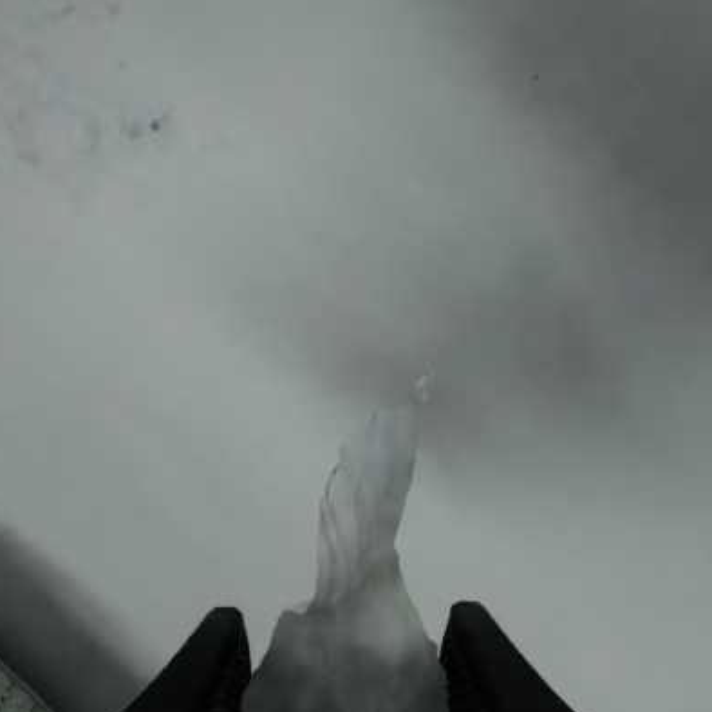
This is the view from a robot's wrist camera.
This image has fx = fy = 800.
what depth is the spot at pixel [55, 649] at 9.4 inches
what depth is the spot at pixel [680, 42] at 7.6 inches
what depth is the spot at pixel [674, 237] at 8.0 inches
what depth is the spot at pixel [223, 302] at 8.4 inches
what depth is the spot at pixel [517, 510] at 8.7 inches
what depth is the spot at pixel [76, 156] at 8.1 inches
